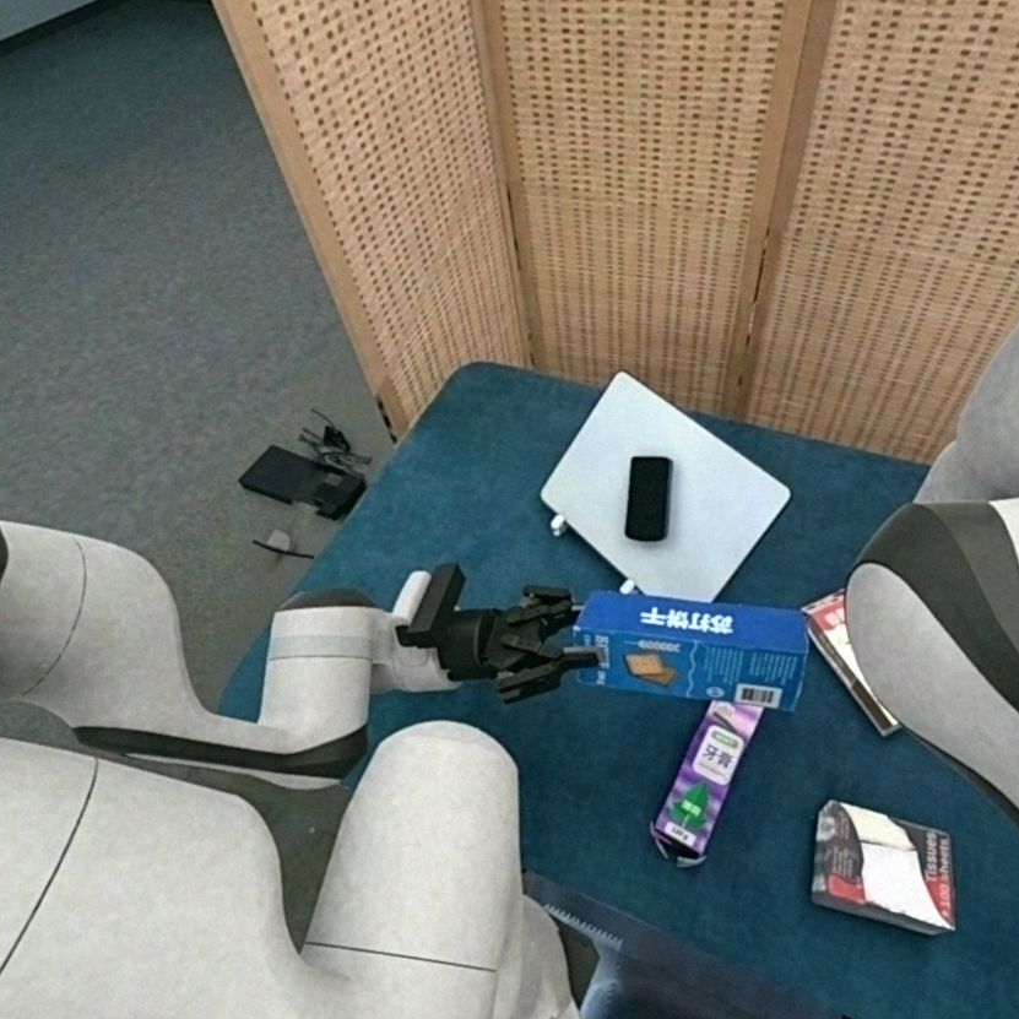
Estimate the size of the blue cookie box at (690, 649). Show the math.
True size ~ 21.1 cm
Edges: (573, 636), (806, 662)
Size in pixels = sqrt((806 - 573)**2 + (662 - 636)**2) = 234 px
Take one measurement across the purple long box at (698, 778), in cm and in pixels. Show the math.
True size ~ 5.2 cm
Edges: (679, 771), (726, 789)
Size in pixels = sqrt((726 - 679)**2 + (789 - 771)**2) = 50 px
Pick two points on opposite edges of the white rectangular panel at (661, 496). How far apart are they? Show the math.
True size ~ 22.4 cm
Edges: (612, 566), (709, 429)
Size in pixels = sqrt((709 - 612)**2 + (566 - 429)**2) = 168 px
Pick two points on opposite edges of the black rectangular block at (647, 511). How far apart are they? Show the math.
True size ~ 11.0 cm
Edges: (645, 541), (652, 456)
Size in pixels = sqrt((652 - 645)**2 + (541 - 456)**2) = 85 px
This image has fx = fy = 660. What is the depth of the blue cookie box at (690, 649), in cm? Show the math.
Distance = focal length * true size / size in pixels = 660 * 21.1 / 234 = 59.5 cm
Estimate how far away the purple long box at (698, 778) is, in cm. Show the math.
Distance = focal length * true size / size in pixels = 660 * 5.2 / 50 = 68.6 cm
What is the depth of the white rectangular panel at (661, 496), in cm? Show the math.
Distance = focal length * true size / size in pixels = 660 * 22.4 / 168 = 88.0 cm
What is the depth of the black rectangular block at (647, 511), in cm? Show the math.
Distance = focal length * true size / size in pixels = 660 * 11.0 / 85 = 85.4 cm
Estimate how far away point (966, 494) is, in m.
0.34
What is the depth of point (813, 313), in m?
1.29
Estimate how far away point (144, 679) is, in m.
0.46
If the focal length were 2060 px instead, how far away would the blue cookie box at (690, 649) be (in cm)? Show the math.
Distance = focal length * true size / size in pixels = 2060 * 21.1 / 234 = 185.8 cm
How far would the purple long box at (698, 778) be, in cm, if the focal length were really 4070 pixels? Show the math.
Distance = focal length * true size / size in pixels = 4070 * 5.2 / 50 = 423.3 cm
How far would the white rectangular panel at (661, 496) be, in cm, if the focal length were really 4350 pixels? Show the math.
Distance = focal length * true size / size in pixels = 4350 * 22.4 / 168 = 580.0 cm
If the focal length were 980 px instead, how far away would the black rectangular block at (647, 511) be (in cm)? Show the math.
Distance = focal length * true size / size in pixels = 980 * 11.0 / 85 = 126.8 cm
